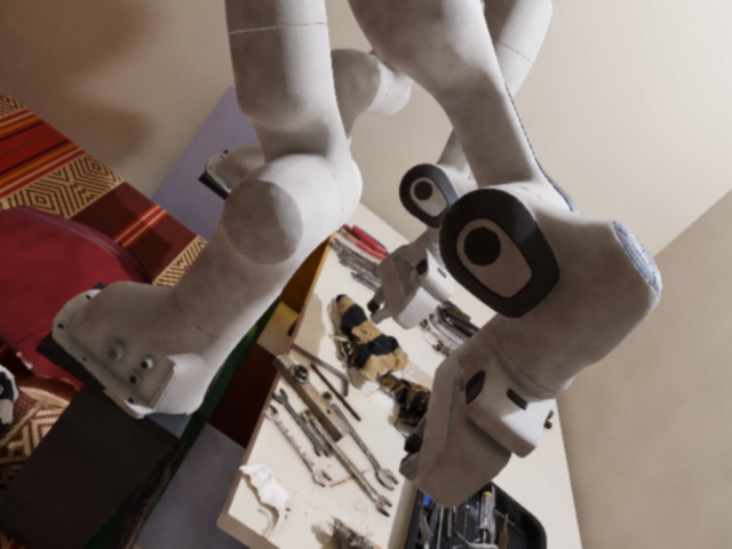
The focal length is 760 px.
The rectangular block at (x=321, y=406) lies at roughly 4 feet from the camera.
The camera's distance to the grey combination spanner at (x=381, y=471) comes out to 4 feet.
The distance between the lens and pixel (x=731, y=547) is 4 feet.
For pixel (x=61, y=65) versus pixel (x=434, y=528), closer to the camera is pixel (x=434, y=528).
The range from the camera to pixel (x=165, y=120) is 6 feet.
